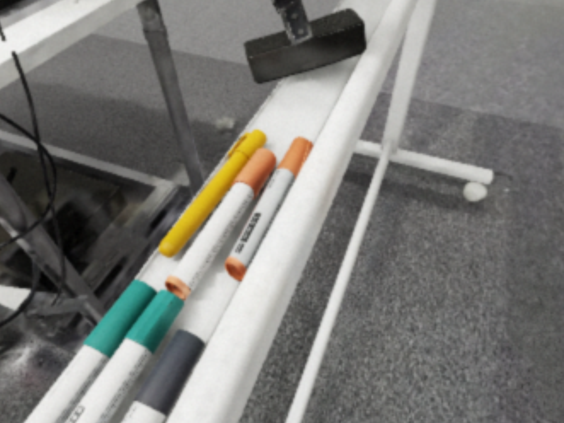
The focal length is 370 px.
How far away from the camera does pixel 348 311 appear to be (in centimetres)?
105.3

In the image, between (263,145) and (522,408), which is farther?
(522,408)

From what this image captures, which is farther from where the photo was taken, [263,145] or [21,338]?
[21,338]

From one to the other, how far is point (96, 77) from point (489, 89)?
6.429ft

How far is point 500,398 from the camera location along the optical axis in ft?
2.91

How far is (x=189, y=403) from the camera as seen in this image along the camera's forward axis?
17.7cm

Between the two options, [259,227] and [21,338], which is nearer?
[259,227]

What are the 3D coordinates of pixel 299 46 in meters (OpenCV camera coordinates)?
(0.018, -0.166, 0.377)

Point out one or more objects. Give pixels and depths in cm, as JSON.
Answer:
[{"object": "orange capped marker", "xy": [193, 270], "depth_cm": 23.3}, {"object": "black capped marker", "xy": [140, 417], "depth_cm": 17.9}, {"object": "black whiteboard eraser", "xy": [334, 41], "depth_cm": 37.8}]

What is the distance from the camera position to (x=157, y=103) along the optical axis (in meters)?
1.77

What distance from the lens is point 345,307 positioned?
3.478 ft

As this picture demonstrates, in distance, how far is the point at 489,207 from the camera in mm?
1289

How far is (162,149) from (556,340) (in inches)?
59.13

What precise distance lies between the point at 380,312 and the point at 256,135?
2.840 feet

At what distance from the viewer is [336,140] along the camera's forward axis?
0.30 meters

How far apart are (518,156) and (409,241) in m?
0.67

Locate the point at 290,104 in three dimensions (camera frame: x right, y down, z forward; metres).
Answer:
(0.009, -0.107, 0.373)

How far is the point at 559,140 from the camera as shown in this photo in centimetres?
151.0
